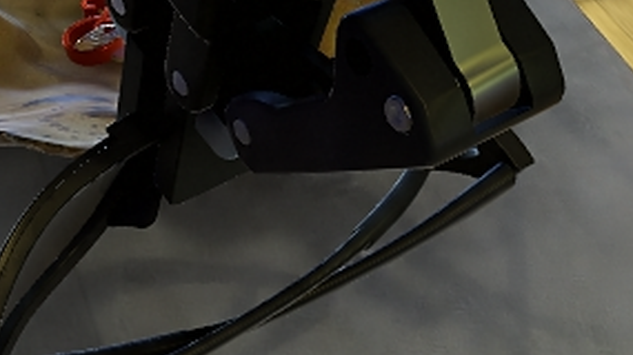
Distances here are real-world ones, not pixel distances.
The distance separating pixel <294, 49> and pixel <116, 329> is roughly 0.165m.
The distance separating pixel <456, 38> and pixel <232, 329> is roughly 0.095m.
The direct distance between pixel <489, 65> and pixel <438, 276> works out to 0.217m.
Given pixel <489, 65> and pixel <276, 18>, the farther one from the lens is pixel <276, 18>.
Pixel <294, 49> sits 0.220m from the camera.
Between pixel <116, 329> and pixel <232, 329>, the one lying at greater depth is pixel <116, 329>.
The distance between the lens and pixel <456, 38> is 0.169m.
